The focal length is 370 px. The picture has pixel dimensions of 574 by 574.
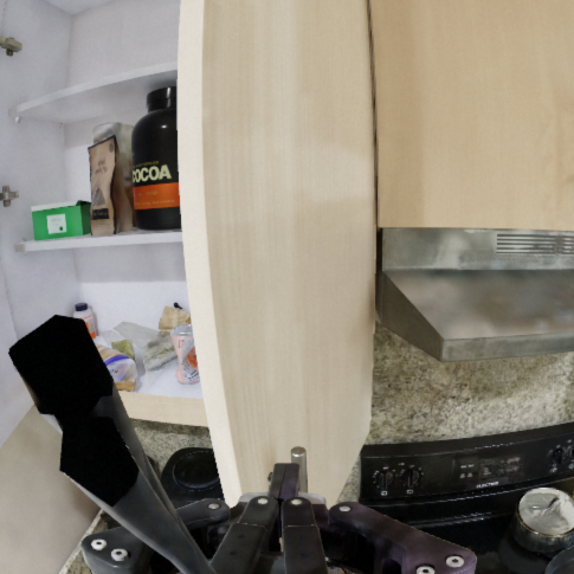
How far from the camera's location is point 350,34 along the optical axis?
15.95 inches

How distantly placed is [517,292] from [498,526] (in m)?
0.889

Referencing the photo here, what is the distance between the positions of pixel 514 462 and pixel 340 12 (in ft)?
3.781

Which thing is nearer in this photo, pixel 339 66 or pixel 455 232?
pixel 339 66

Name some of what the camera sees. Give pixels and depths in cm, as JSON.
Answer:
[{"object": "brown pouch", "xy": [107, 204], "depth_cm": 68.6}]

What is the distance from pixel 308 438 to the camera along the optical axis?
0.369 m

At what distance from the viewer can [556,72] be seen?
0.435 meters

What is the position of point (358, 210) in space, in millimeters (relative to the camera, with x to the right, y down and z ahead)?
(91, -100, 472)

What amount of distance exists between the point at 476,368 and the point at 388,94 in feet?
2.424

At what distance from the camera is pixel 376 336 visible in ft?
2.981

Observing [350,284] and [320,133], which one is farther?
[350,284]

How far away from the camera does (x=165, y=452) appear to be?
1.095 meters

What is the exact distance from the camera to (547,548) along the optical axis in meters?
0.689

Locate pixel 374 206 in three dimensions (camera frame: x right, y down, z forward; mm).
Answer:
(134, -124, 556)

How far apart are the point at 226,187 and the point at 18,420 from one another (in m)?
0.819

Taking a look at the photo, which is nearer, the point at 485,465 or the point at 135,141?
the point at 135,141

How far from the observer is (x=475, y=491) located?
92.6 centimetres

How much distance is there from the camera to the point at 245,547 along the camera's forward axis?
95 millimetres
